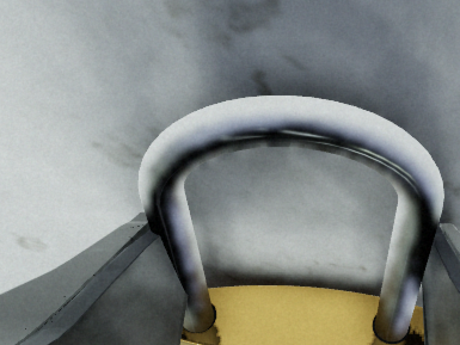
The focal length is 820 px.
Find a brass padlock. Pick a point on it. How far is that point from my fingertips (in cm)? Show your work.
Where the fingertips would meet: pixel (293, 206), depth: about 14.7 cm
Brass padlock: pixel (275, 333), depth: about 17.1 cm
Ahead = object depth - fingertip depth = 17.1 - 14.7 = 2.4 cm
Right of the fingertips: about -0.4 cm
Down from the fingertips: about 2.5 cm
Straight-line distance = sqrt(ahead^2 + right^2 + down^2) = sqrt(2.4^2 + (-0.4)^2 + 2.5^2) = 3.5 cm
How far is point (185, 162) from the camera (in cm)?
11.5
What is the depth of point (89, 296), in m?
0.104
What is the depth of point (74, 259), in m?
0.119
